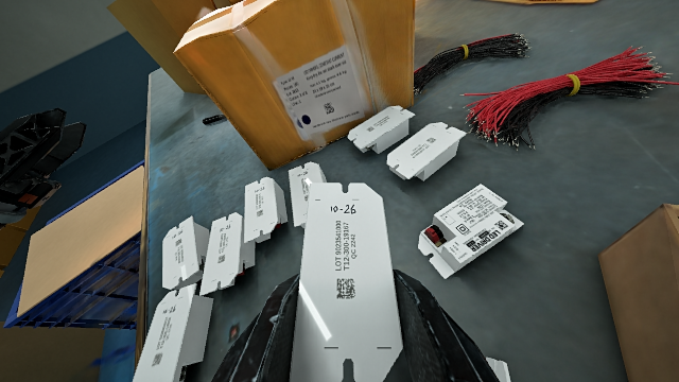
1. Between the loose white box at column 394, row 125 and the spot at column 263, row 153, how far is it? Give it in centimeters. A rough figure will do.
The distance is about 18cm.
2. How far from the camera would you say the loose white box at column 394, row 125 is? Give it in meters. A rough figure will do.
That's 0.25m.
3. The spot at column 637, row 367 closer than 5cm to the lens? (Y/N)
N
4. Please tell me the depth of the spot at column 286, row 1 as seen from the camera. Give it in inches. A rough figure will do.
7in from the camera.
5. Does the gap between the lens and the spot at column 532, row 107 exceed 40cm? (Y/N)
N
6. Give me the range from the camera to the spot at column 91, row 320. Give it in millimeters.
Approximately 656mm.
